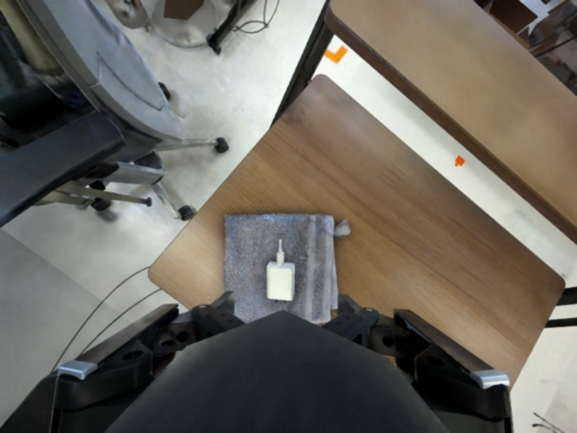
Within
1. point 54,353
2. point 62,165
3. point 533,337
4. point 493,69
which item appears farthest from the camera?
point 54,353

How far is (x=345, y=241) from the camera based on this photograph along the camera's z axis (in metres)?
0.329

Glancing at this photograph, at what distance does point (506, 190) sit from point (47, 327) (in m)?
2.573

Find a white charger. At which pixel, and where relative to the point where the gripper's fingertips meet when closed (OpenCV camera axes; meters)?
[278, 279], offset (-0.012, 0.012, 0.092)

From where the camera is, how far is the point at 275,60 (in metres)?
1.082

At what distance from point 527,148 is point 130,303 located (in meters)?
1.351

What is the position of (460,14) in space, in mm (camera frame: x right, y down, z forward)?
(209, -244, 232)

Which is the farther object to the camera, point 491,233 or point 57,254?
point 57,254

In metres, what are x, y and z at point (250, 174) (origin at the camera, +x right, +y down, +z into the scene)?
(-0.063, -0.069, 0.318)

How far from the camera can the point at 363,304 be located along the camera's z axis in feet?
1.068

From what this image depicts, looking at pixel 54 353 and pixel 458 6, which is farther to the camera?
pixel 54 353

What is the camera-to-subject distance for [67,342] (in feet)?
2.896

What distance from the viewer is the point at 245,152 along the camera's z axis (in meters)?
1.030

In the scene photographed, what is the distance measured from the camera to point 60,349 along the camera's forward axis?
0.877m

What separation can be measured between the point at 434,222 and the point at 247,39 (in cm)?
132.8

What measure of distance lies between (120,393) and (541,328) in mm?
629

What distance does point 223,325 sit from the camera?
83 millimetres

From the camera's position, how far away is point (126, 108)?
408 millimetres
